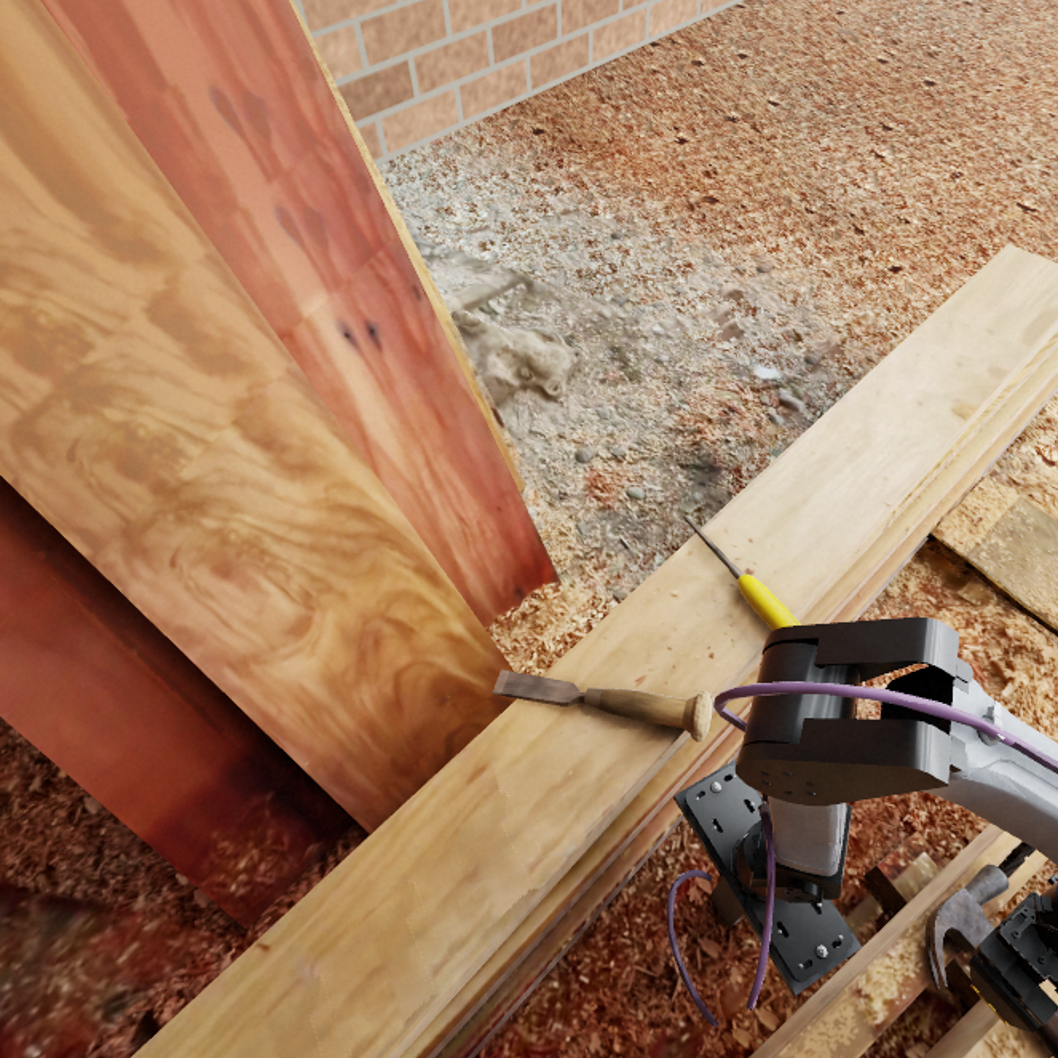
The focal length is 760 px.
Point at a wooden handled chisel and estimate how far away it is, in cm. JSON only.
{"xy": [629, 699], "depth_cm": 79.6}
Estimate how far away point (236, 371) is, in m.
0.722
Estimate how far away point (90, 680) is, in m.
0.736
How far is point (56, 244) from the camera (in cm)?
61.4
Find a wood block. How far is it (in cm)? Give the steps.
Pixel: (892, 872)
Endpoints: (879, 895), (933, 849)
Size in pixels = √((933 - 879)² + (895 - 849)²) = 71 px
Actual size ≈ 8.7 cm
Depth = focal length · actual size / size in pixels = 760 · 8.7 / 71 = 93.1 cm
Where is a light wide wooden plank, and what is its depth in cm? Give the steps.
Pixel: (466, 859)
Endpoints: (313, 887), (434, 1017)
Size in pixels = √((434 - 313)² + (1017 - 887)²) = 178 px
Actual size ≈ 16.3 cm
Depth = focal length · actual size / size in pixels = 760 · 16.3 / 178 = 69.6 cm
